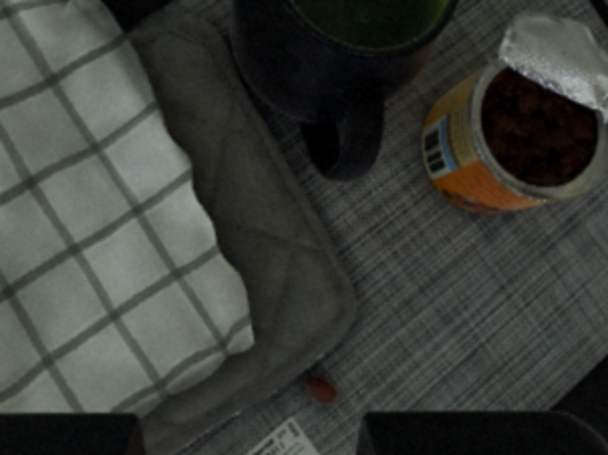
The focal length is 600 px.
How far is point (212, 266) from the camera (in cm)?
29.8
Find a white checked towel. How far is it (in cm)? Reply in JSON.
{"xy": [61, 228], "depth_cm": 29.4}
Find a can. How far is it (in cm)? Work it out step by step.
Location: (588, 91)
Opposite edges: (473, 72), (594, 185)
Apparent size = sqrt((594 - 473)^2 + (185 - 72)^2) = 166 px
Physical size ≈ 8.7 cm
Distance = focal length * physical size / apparent size = 600 * 8.7 / 166 = 31.4 cm
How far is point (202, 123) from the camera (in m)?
0.333
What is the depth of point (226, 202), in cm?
33.0
